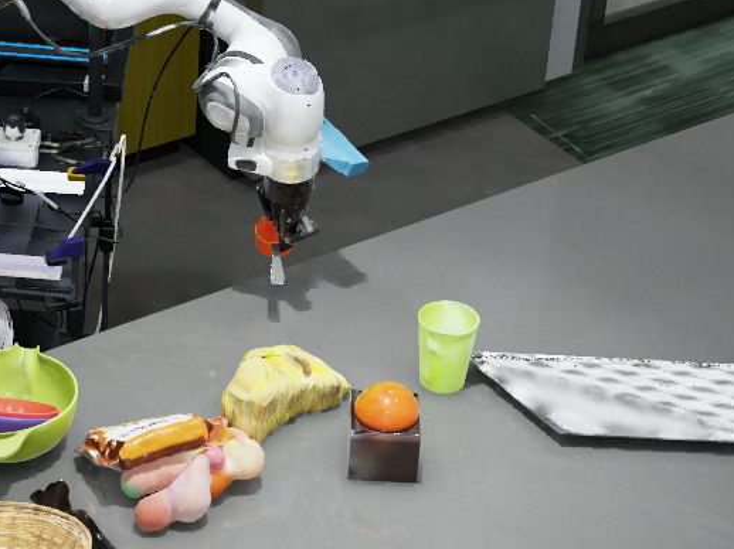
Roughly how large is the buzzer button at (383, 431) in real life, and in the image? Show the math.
Real size ≈ 13.5 cm
Edges: (381, 480), (386, 382)
Size in pixels = sqrt((386 - 381)^2 + (480 - 382)^2) = 98 px
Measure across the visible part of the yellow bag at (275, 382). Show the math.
Real size ≈ 11.2 cm
Edges: (258, 348), (293, 415)
Size in pixels = sqrt((293 - 258)^2 + (415 - 348)^2) = 76 px
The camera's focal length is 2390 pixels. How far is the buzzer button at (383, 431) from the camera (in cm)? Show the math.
Depth = focal length * real size / size in pixels = 2390 * 13.5 / 98 = 329.2 cm
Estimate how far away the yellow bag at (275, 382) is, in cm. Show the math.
Depth = focal length * real size / size in pixels = 2390 * 11.2 / 76 = 352.2 cm
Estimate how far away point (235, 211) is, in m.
5.543
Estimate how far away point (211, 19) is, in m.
3.421
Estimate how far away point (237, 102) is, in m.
3.283
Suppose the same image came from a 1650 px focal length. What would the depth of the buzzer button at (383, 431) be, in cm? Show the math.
Depth = focal length * real size / size in pixels = 1650 * 13.5 / 98 = 227.3 cm
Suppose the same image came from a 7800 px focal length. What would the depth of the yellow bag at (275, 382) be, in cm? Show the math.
Depth = focal length * real size / size in pixels = 7800 * 11.2 / 76 = 1149.5 cm
